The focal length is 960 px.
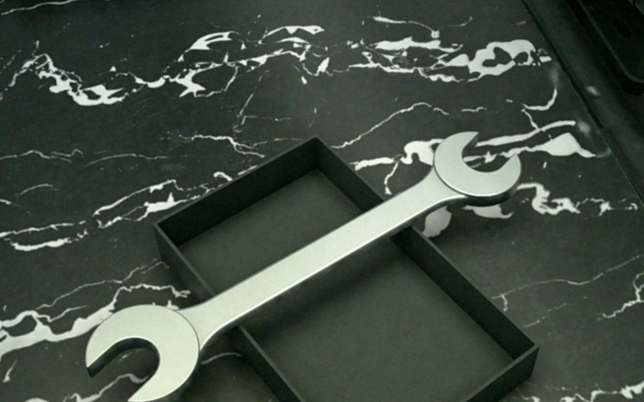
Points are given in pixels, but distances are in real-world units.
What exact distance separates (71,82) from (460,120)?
8.73 inches

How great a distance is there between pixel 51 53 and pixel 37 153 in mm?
81

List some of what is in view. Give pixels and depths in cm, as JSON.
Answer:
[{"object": "silver wrench", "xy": [110, 337], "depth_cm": 40.2}]

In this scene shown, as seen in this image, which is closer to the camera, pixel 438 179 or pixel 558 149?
pixel 438 179

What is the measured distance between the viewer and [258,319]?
1.453 feet

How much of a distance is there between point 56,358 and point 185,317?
69 mm

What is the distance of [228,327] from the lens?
40.8cm

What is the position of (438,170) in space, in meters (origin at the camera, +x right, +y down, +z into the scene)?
(0.056, -0.015, 0.459)

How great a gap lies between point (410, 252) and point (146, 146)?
15.9cm

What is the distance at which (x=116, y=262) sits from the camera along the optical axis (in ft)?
1.539

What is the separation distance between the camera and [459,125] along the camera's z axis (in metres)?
0.524

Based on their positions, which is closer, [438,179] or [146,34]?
[438,179]

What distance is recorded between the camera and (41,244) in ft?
1.566

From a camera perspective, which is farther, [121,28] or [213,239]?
[121,28]

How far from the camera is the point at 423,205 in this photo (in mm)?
447

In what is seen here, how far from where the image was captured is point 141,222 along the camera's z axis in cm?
48.5

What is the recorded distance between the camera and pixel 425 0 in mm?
596

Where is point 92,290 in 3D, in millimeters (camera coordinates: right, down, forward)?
(-108, 42, 459)
